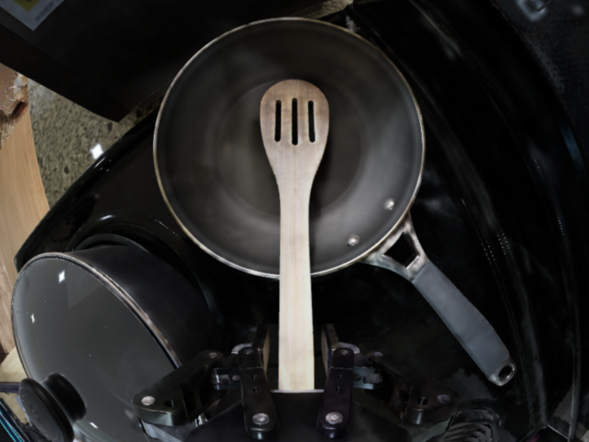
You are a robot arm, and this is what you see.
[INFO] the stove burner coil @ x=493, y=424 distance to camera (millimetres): 226
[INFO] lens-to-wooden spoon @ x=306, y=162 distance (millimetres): 200
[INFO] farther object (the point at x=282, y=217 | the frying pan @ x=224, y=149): frying pan @ x=224, y=149
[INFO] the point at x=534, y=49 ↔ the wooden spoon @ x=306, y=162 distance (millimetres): 181
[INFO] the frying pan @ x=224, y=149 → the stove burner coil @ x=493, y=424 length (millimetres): 496
